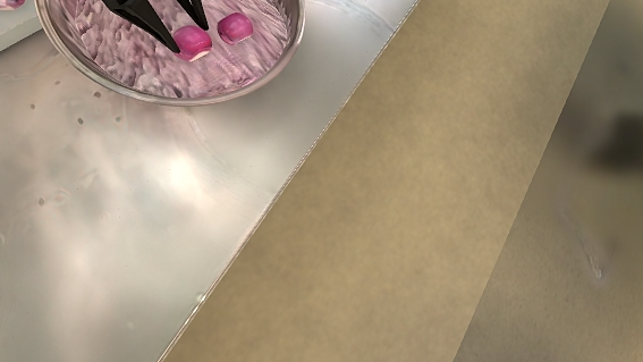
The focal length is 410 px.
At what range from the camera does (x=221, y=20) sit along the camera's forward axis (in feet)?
1.831

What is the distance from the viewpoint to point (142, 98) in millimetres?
530

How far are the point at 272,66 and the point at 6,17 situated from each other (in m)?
0.351

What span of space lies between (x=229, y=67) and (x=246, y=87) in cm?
4.0

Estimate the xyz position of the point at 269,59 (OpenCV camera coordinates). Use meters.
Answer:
(-0.067, -0.169, 0.594)

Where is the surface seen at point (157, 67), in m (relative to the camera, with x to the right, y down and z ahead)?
(-0.201, -0.142, 0.557)

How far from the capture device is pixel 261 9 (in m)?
0.619

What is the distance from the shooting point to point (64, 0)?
0.579 metres

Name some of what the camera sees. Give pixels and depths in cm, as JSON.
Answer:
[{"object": "onion", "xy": [195, 44], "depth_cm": 52.9}]

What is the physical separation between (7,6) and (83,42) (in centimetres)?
12.9

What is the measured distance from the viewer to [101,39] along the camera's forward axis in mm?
570

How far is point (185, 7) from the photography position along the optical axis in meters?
0.537

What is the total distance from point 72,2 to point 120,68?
119 millimetres

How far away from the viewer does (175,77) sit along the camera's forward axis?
1.826 ft

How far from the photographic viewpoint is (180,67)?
0.557 meters
